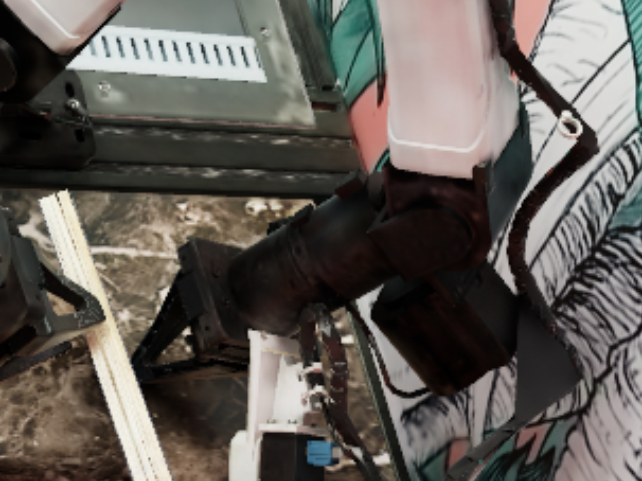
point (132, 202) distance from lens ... 118cm
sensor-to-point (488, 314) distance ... 102cm
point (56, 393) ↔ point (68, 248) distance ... 12cm
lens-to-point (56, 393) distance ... 108cm
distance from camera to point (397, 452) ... 125cm
